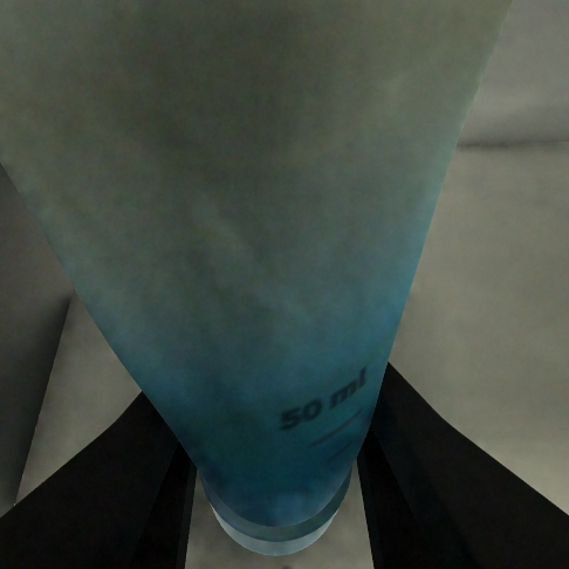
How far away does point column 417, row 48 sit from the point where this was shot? Point column 417, row 48 lies at roughly 4.2 centimeters from the camera.
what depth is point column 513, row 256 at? The camera depth at point column 513, row 256 is 22.8 centimeters.
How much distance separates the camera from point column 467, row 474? From the lens, point column 467, row 474 is about 6.5 centimeters away.
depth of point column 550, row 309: Seen from the camera, point column 550, row 309 lies at a depth of 21.1 centimeters.
